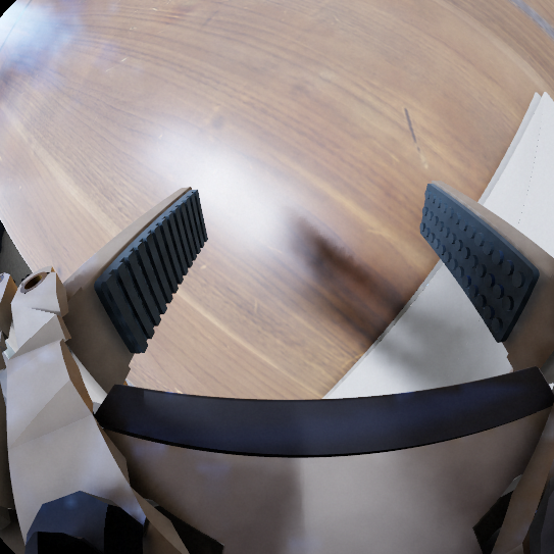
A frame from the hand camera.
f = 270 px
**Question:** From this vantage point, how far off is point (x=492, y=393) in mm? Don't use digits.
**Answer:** eighteen millimetres

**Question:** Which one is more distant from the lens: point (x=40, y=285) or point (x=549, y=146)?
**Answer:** point (x=549, y=146)

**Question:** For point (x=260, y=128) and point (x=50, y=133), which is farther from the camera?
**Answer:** point (x=50, y=133)

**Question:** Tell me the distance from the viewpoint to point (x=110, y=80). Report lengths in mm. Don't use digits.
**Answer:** one hundred fifty-one millimetres

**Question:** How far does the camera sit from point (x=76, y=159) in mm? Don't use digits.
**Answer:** one hundred seventy millimetres

